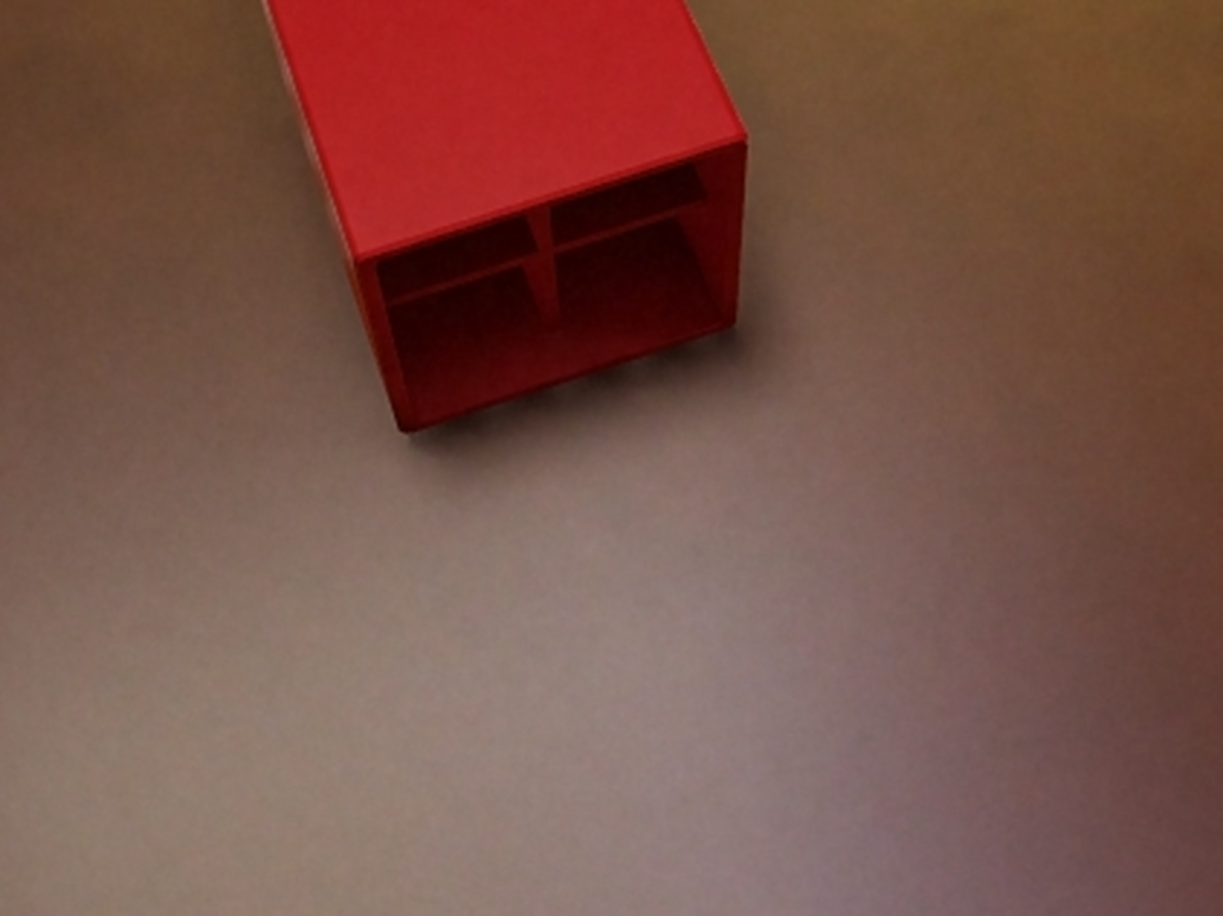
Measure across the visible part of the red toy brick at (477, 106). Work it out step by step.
True span ≈ 3.2 cm
Endpoints: (310, 162), (700, 32)
Span in the image = sqrt((700 - 310)^2 + (162 - 32)^2) = 411 px
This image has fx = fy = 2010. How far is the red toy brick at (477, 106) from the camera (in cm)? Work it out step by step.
Distance = focal length * true span / span in the image = 2010 * 3.2 / 411 = 15.6 cm
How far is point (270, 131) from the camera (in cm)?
19.3
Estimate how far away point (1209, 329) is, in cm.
17.9
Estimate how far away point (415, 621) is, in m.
0.167
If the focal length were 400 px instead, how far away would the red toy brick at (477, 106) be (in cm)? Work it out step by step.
Distance = focal length * true span / span in the image = 400 * 3.2 / 411 = 3.1 cm
